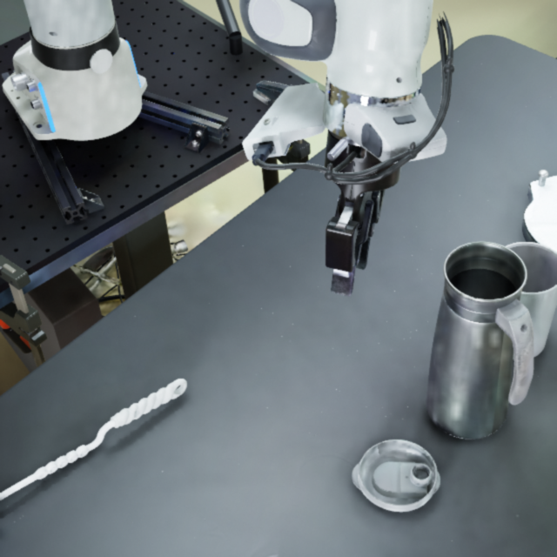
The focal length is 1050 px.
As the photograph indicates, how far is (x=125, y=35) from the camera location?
170.8cm

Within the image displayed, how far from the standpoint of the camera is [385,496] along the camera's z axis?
1.147m

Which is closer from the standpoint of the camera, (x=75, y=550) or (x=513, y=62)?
(x=75, y=550)

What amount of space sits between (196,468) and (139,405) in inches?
3.89

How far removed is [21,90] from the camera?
1465 mm

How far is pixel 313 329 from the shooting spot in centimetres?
132.0

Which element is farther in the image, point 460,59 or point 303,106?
point 460,59

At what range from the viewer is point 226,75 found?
1.618 meters

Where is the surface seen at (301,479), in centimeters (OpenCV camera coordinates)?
(2.6, 22.5, 116.8)

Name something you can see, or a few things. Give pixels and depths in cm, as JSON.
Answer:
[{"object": "bottle lid", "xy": [399, 477], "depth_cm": 115.2}, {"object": "brush", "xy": [170, 393], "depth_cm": 122.9}, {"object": "tall silver container", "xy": [467, 393], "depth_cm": 113.2}]

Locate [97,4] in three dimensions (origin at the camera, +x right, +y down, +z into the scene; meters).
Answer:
(-0.231, -0.349, 1.336)

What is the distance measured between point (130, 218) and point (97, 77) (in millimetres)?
193

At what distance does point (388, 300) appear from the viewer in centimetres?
134.7

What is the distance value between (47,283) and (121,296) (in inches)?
20.17

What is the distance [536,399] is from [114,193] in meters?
0.625

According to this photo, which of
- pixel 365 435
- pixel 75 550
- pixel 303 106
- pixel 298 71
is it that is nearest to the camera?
pixel 303 106

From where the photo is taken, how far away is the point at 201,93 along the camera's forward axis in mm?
1589

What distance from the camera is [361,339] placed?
130.4 centimetres
